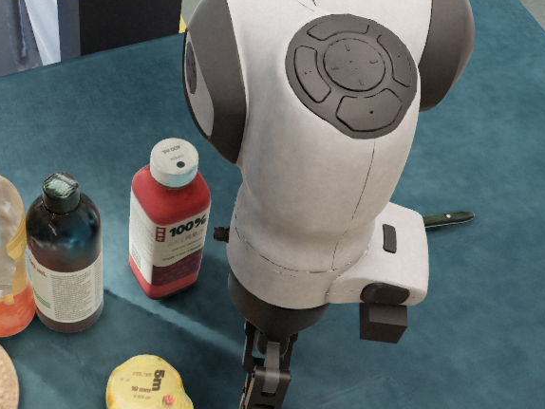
Prompt: does point (50,48) exceed 2800 mm in distance from the camera
A. No B. Yes
Response: A

Prompt: What's the distance to point (533,125) from the camera position?
A. 2279 mm B. 499 mm C. 233 mm D. 1066 mm
Response: D

Prompt: In this image, which is closer: the yellow tape measure at (140,405) or point (190,299)?
A. point (190,299) B. the yellow tape measure at (140,405)
Response: B

Prompt: is the red juice bottle at (179,210) further away than 1000 mm from cam
A. No B. Yes
Response: A

